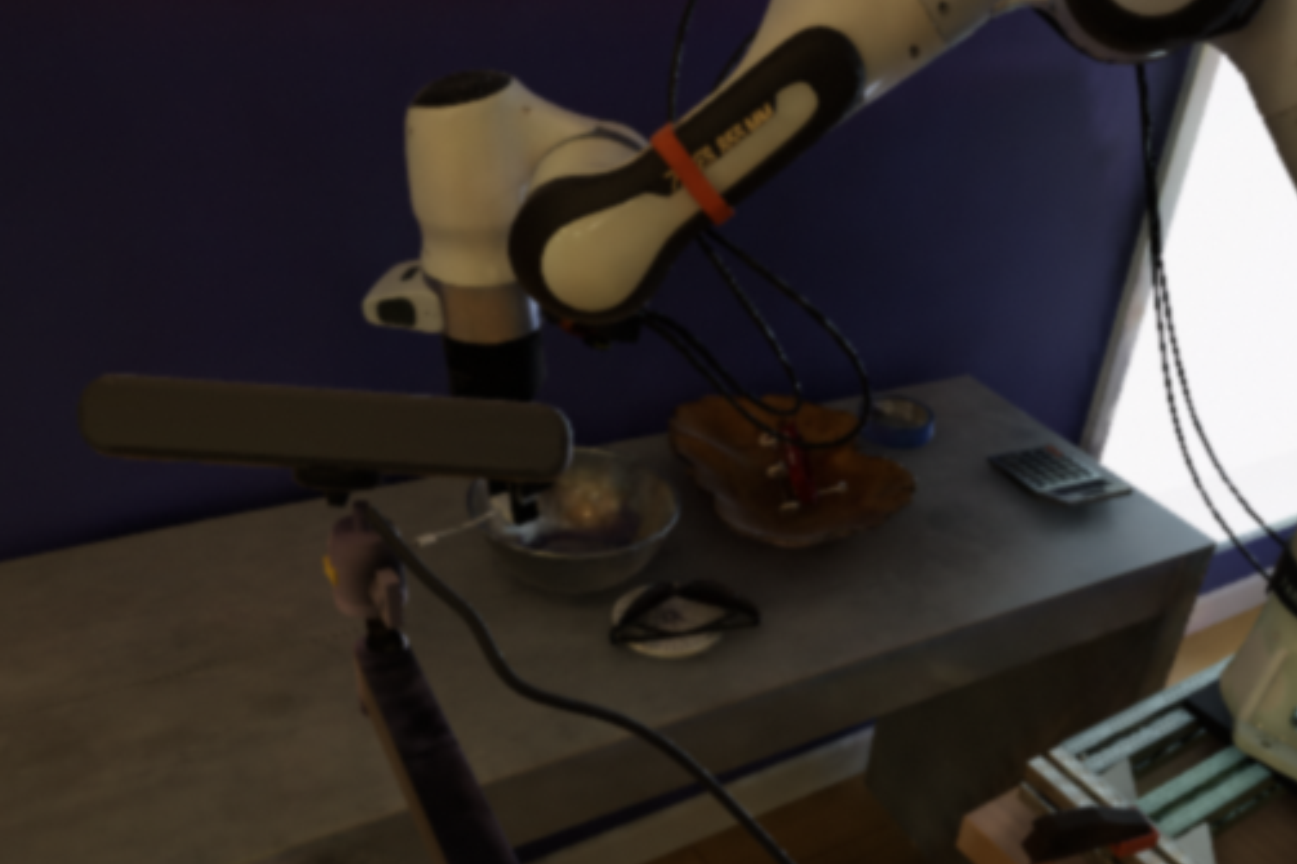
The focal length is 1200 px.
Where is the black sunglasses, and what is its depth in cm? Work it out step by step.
Pixel: (715, 597)
Endpoints: (621, 617), (744, 600)
Size in pixels = √((744 − 621)² + (617 − 600)²) = 124 px
Physical size ≈ 11.2 cm
Depth = focal length × physical size / size in pixels = 1200 × 11.2 / 124 = 108.4 cm
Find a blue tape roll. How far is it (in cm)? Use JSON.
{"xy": [898, 408], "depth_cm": 150.1}
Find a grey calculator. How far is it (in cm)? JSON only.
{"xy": [1030, 475], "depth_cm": 138.5}
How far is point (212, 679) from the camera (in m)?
0.975
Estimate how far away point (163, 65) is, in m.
0.940
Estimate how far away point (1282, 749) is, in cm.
92.9
